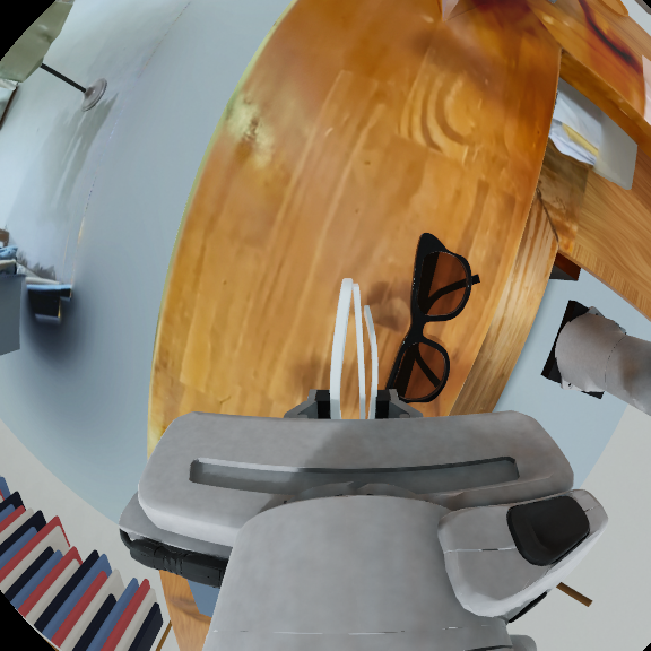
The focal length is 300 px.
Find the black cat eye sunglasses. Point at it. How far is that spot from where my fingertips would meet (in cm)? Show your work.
Where the fingertips would meet: pixel (352, 397), depth ≈ 20.3 cm
Black cat eye sunglasses: pixel (415, 378), depth ≈ 26.9 cm
Forward = object depth - fingertip depth = 26.9 - 20.3 = 6.6 cm
Right of the fingertips ≈ 5.8 cm
Down from the fingertips ≈ -0.1 cm
Total distance = √(forward² + right² + down²) = √(6.6² + 5.8² + (-0.1)²) = 8.8 cm
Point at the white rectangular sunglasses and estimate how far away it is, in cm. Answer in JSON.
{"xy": [336, 408], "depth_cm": 18.6}
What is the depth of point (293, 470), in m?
0.115
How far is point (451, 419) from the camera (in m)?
0.144
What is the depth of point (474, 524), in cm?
6.5
